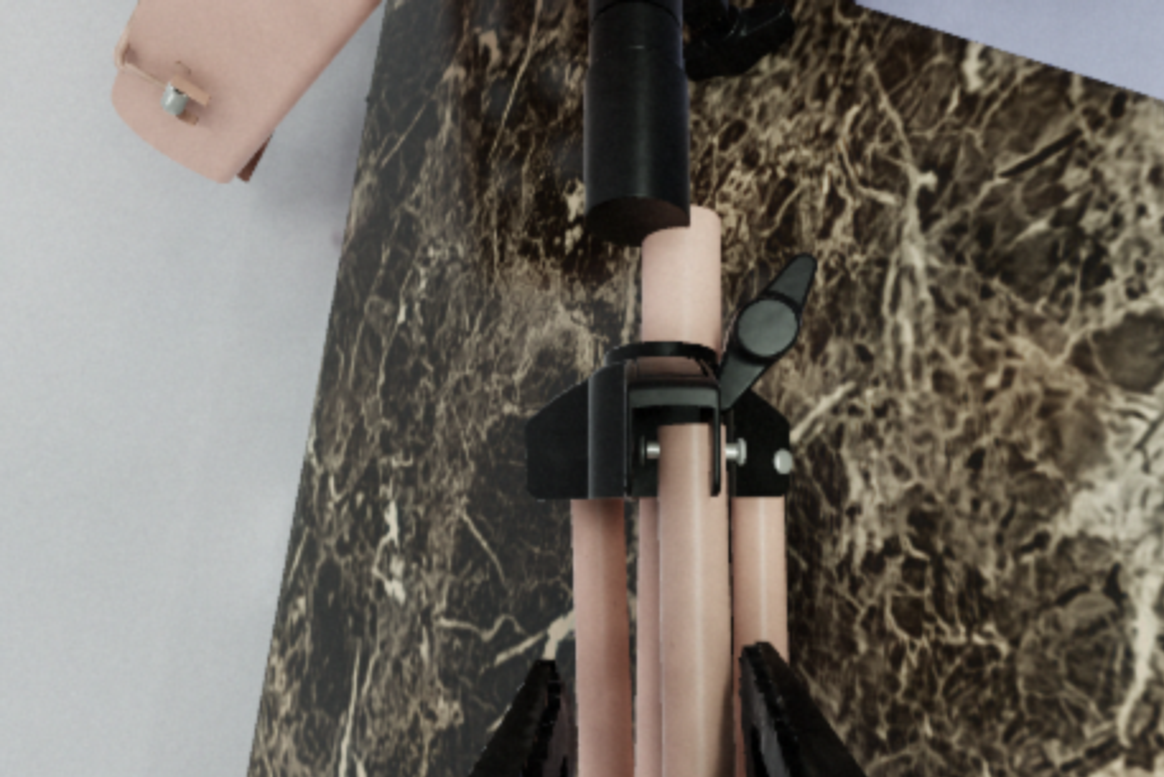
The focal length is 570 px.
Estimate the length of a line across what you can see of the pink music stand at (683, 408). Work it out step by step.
Actual size ≈ 5.5 cm
Edge pixels: (552, 398), (783, 416)
Size in pixels = √((783 − 552)² + (416 − 398)²) = 232 px
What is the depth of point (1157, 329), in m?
0.116
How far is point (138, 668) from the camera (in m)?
0.287
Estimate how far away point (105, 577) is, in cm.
27.4
